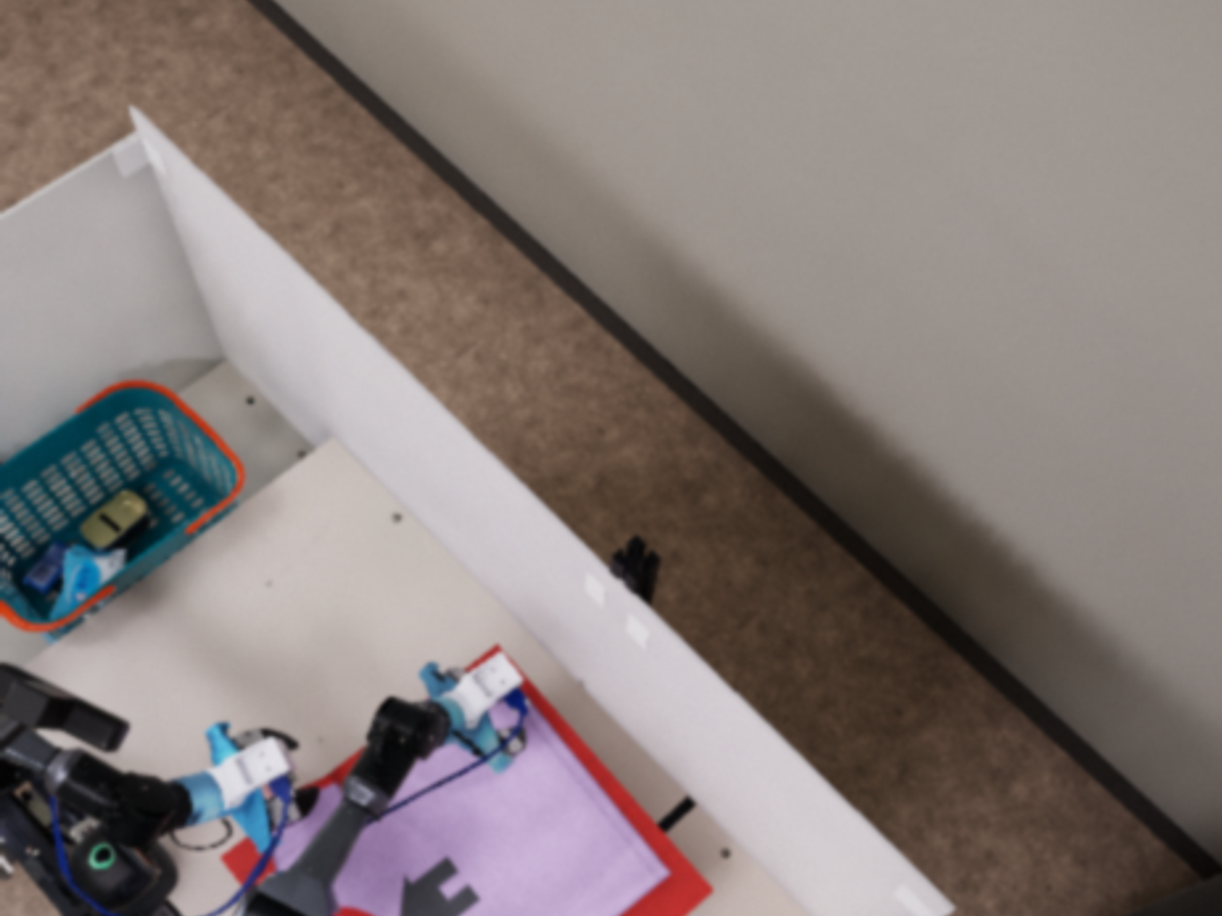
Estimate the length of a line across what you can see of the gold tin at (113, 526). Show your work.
True size ~ 10.0 cm
Opposite edges: (92, 545), (143, 501)
Apparent size = sqrt((143 - 92)**2 + (545 - 501)**2) = 67 px
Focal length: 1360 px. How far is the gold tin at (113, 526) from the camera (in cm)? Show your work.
Distance from the camera = focal length * true size / apparent size = 1360 * 10.0 / 67 = 203.0 cm
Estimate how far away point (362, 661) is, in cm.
193.8
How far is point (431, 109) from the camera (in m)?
3.09
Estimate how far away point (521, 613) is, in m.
1.94
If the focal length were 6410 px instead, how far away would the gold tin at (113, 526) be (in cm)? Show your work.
Distance from the camera = focal length * true size / apparent size = 6410 * 10.0 / 67 = 956.7 cm
